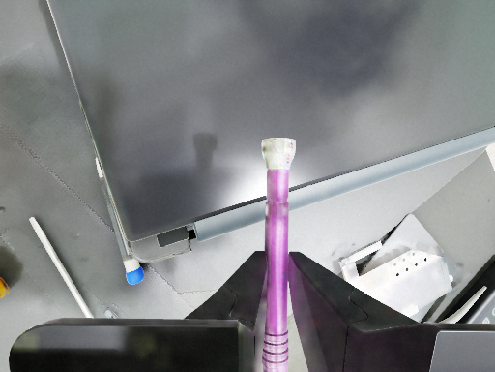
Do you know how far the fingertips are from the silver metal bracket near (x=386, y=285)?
18.1 cm

